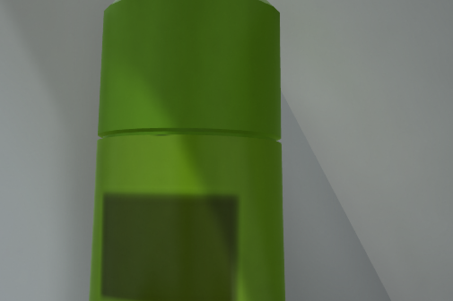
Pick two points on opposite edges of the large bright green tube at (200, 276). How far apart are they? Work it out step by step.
True span ≈ 2.9 cm
Edge pixels: (89, 276), (284, 276)
Apparent span = 284 − 89 = 195 px
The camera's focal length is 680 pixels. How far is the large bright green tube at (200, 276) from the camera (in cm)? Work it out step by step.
Depth = focal length × true span ÷ apparent span = 680 × 2.9 ÷ 195 = 10.1 cm
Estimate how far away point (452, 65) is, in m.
0.080
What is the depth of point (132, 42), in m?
0.098
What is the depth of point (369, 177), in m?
0.110
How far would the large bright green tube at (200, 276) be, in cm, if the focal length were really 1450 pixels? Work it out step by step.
Depth = focal length × true span ÷ apparent span = 1450 × 2.9 ÷ 195 = 21.6 cm
